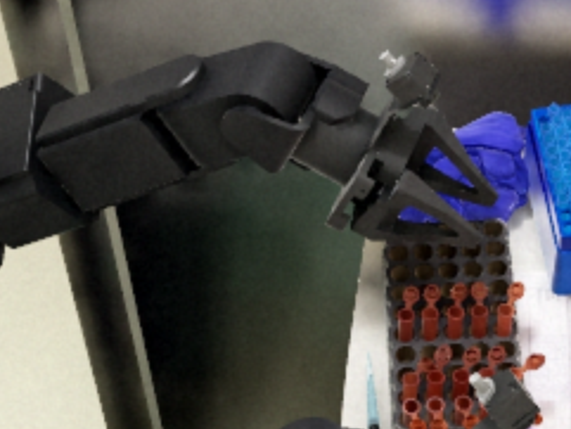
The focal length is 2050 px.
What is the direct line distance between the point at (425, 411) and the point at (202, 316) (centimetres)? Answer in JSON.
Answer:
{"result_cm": 57}
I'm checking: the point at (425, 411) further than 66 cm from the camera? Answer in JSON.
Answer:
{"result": true}
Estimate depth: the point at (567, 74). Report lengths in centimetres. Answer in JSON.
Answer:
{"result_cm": 165}
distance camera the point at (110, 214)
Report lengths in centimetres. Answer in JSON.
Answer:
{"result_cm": 187}
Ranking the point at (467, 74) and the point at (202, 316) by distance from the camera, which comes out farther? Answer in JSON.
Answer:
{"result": "point at (202, 316)"}
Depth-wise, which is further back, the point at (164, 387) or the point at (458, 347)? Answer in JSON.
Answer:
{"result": "point at (164, 387)"}
